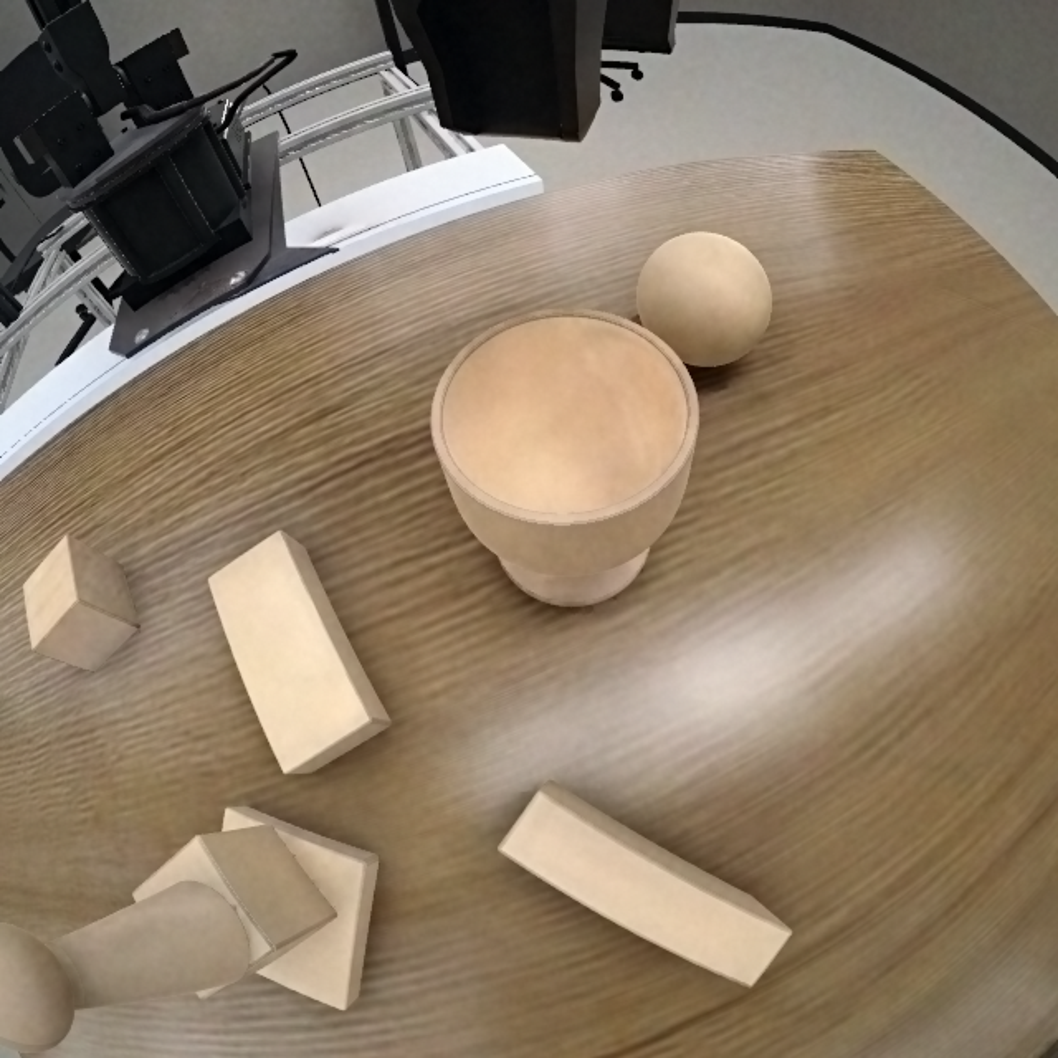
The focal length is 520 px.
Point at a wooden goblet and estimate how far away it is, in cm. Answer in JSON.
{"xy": [564, 495], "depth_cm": 11.9}
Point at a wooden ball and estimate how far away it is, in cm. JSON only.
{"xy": [713, 326], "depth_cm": 12.8}
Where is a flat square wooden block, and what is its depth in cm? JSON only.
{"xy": [343, 954], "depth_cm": 9.2}
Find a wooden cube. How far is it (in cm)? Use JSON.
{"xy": [96, 617], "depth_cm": 12.4}
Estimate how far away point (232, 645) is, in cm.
12.1
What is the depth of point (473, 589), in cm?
13.6
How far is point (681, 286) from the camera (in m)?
0.126
